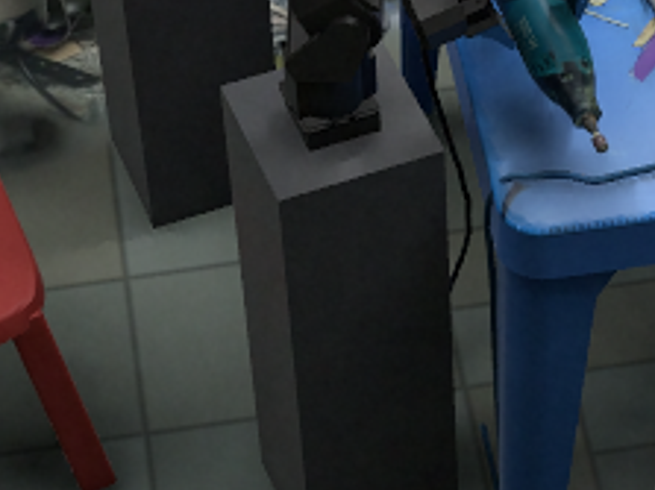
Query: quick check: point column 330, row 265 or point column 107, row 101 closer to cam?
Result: point column 330, row 265
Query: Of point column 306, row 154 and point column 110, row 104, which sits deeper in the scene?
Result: point column 110, row 104
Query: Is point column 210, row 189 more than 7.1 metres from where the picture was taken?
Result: no
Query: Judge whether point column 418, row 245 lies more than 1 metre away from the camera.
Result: yes
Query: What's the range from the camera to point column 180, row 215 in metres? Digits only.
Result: 3.11
